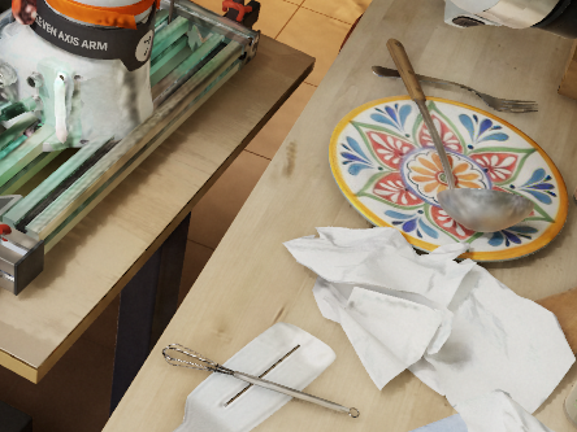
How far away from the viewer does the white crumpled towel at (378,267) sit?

95.0 centimetres

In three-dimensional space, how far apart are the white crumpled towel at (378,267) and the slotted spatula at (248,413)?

19.6 centimetres

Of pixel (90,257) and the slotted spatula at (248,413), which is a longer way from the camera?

Pixel (90,257)

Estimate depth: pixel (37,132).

107.2 centimetres

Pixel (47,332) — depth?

94.4 centimetres

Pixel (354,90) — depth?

121.5 centimetres

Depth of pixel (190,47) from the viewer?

130.8 centimetres

